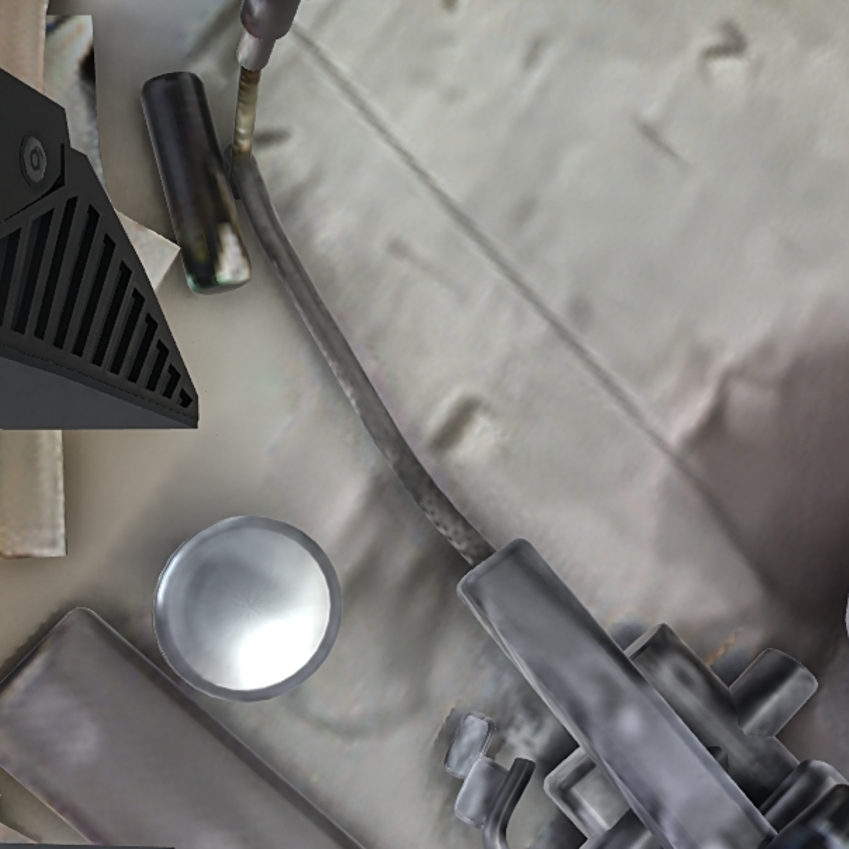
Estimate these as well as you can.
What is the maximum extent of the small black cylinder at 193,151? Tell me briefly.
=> 0.045 m.
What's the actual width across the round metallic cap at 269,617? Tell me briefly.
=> Best guess: 0.031 m.
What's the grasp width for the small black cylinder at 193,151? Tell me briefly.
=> It's about 0.013 m across.
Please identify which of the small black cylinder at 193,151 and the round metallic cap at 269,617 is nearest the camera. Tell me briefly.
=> The round metallic cap is nearer.
